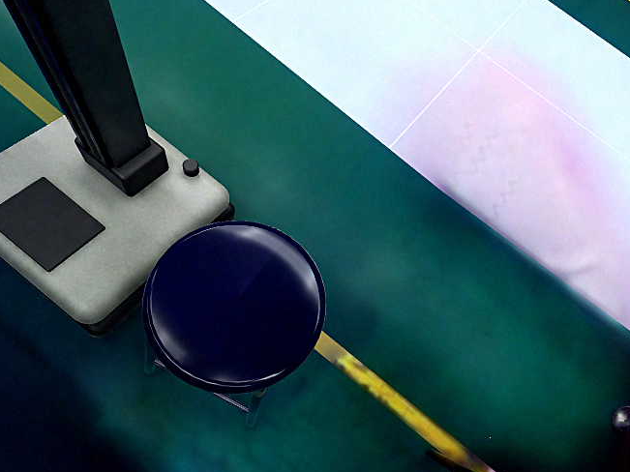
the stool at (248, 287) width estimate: 30.6 centimeters
